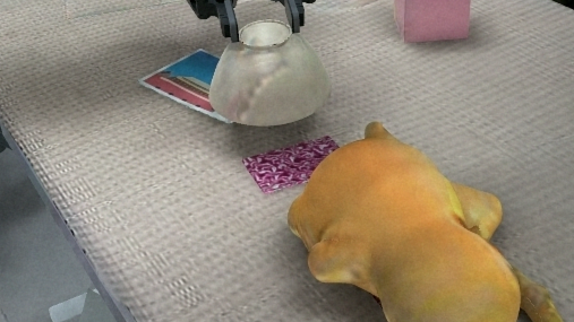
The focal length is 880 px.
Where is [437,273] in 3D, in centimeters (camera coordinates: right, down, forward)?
(9.2, 6.9, 54.1)

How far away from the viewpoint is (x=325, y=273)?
603 mm

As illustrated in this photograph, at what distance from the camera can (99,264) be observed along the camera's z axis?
69.1 centimetres

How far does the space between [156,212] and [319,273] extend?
0.193m

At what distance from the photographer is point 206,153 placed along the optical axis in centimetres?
81.1

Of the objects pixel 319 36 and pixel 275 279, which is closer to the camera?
pixel 275 279

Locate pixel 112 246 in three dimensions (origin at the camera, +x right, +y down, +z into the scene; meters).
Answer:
(-0.141, 0.069, 0.708)

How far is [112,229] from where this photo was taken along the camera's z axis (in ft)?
2.383

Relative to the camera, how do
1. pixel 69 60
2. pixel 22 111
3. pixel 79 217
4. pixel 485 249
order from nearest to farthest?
pixel 485 249 → pixel 79 217 → pixel 22 111 → pixel 69 60

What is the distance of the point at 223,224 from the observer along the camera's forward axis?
72.3 cm

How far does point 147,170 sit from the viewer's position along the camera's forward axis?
795mm

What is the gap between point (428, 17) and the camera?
946 mm

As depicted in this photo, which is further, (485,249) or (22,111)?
(22,111)

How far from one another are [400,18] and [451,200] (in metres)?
0.412

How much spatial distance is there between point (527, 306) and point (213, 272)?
0.231m

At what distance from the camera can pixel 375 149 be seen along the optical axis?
62.7 centimetres

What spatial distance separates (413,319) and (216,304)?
16.4cm

